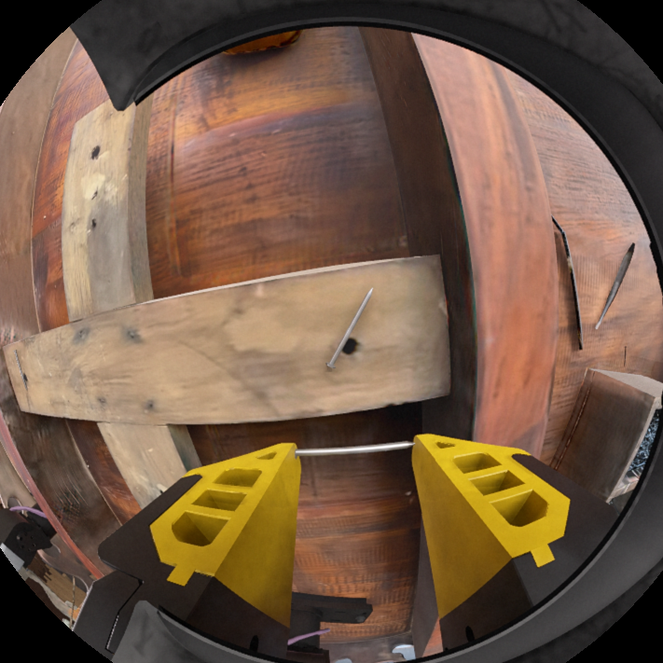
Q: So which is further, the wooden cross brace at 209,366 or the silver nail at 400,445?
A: It would be the wooden cross brace.
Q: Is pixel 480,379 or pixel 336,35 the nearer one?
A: That's pixel 480,379.
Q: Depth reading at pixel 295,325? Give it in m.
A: I'd say 0.134 m.
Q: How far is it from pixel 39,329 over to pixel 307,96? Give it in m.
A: It comes to 0.384 m.
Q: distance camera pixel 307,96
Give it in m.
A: Around 0.162 m.
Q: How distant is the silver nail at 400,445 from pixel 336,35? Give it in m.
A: Close to 0.307 m.
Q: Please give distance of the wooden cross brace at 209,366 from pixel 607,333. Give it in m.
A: Straight line: 0.359 m.
